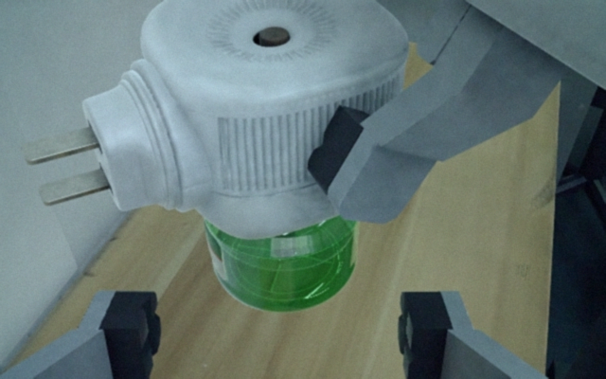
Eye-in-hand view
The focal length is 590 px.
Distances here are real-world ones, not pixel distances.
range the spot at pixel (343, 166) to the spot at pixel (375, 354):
26.9 cm
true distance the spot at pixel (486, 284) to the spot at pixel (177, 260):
21.4 cm
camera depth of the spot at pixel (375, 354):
36.0 cm
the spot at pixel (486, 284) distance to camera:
40.0 cm
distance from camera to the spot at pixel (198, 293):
39.4 cm
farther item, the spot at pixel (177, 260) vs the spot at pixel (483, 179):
the spot at pixel (483, 179)
